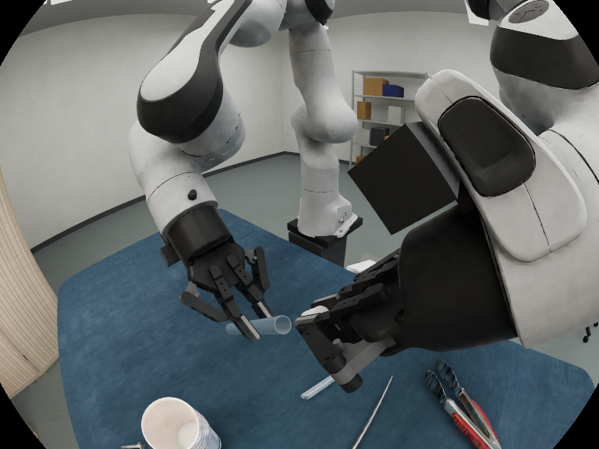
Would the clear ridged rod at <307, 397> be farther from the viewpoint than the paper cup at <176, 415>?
Yes

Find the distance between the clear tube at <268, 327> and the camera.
Approximately 238 millimetres.

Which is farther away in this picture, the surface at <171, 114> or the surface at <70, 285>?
The surface at <70, 285>, by depth.

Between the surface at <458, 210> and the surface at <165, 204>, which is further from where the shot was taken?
I think the surface at <165, 204>.

